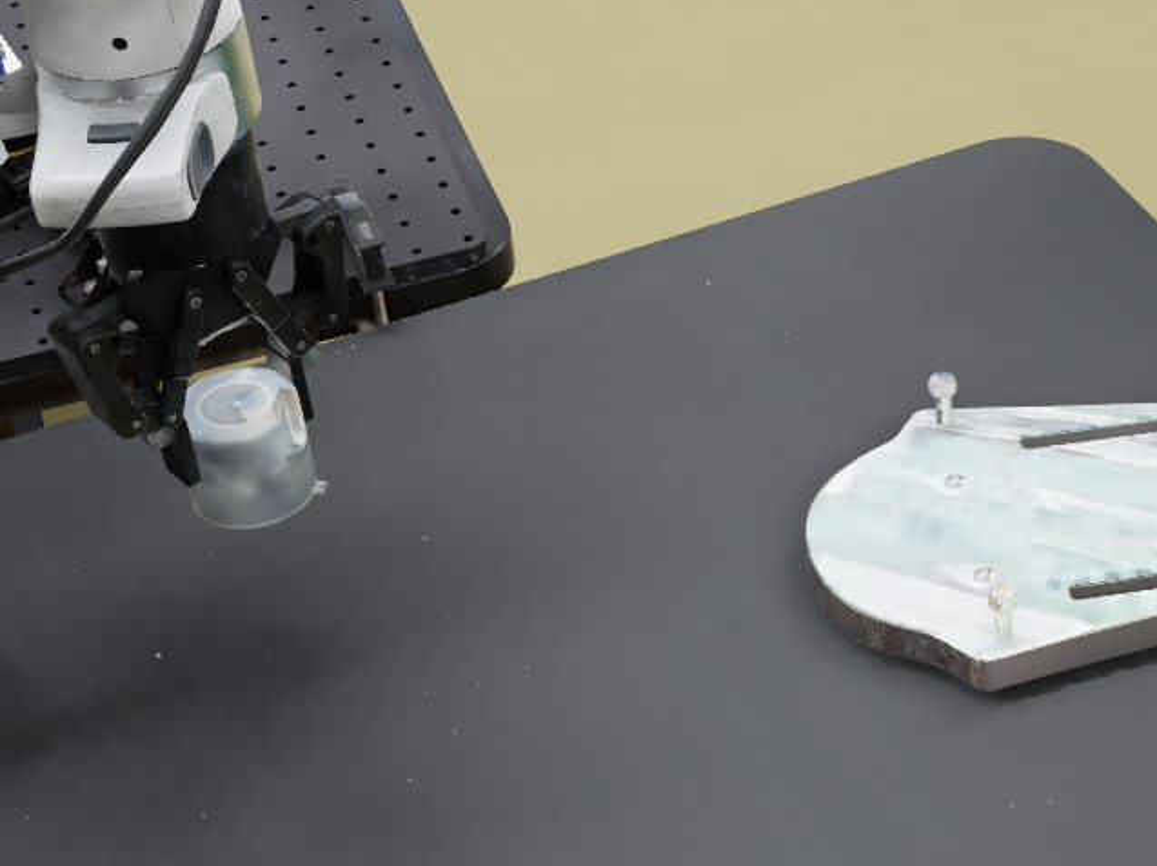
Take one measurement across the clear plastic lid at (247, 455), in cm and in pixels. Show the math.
Real span ≈ 7.5 cm
Edge pixels: (221, 372), (269, 524)
Apparent span = √((269 − 221)² + (524 − 372)²) = 159 px
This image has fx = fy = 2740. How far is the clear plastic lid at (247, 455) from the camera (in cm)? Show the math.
Depth = focal length × real span / apparent span = 2740 × 7.5 / 159 = 129.2 cm
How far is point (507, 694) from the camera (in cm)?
127.2
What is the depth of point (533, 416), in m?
1.435
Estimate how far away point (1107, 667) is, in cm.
125.2
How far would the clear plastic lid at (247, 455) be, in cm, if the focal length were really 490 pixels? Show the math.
Depth = focal length × real span / apparent span = 490 × 7.5 / 159 = 23.1 cm
